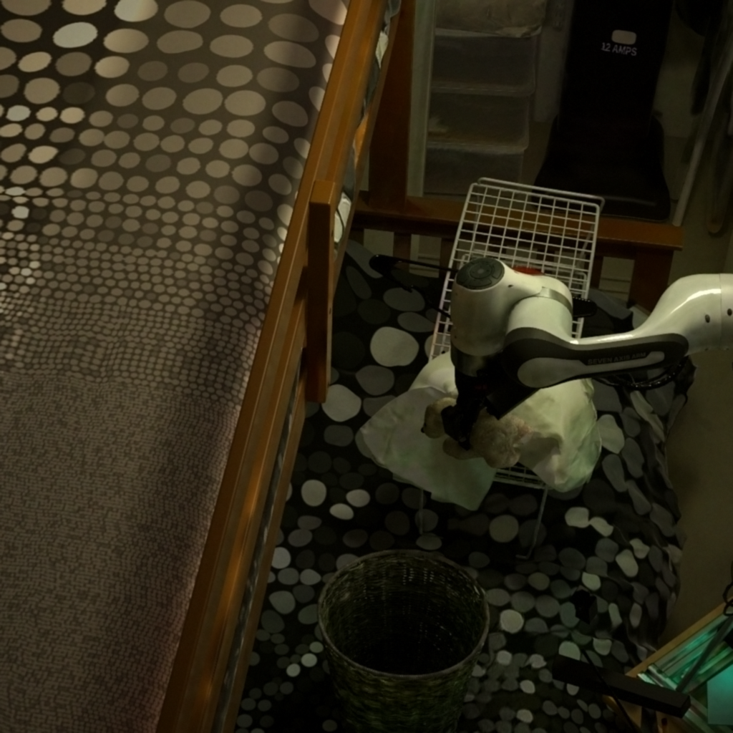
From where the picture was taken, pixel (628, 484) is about twelve feet away.
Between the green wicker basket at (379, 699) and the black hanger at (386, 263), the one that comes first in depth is the green wicker basket.
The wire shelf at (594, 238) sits eleven feet from the camera.
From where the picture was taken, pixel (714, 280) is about nine feet away.
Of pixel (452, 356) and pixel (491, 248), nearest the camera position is pixel (452, 356).
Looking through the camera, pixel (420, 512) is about eleven feet away.
